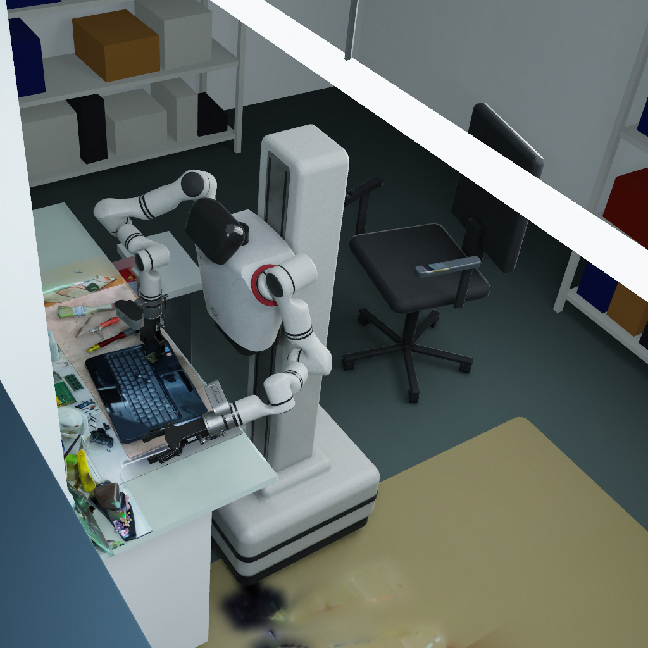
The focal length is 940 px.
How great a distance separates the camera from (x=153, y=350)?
2736mm

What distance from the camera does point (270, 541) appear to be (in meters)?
2.941

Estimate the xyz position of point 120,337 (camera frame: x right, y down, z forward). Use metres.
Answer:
(-0.605, 0.040, 2.781)

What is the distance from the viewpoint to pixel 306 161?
2306 millimetres

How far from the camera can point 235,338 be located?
2.534m

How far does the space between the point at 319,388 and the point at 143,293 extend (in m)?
0.651

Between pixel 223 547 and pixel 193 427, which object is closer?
pixel 193 427

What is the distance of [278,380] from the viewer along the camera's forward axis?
2200 millimetres

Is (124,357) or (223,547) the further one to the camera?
(223,547)

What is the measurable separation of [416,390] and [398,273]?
0.502m

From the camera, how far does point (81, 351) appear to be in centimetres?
273.9

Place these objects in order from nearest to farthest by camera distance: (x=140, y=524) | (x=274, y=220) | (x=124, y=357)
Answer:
1. (x=140, y=524)
2. (x=274, y=220)
3. (x=124, y=357)

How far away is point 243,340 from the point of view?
2.522m

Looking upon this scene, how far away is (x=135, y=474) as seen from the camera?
2.416m

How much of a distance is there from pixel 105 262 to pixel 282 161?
0.975 m

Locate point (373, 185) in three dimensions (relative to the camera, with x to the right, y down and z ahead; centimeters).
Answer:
(19.4, -55.0, 370.4)

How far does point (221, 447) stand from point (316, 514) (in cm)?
61.8
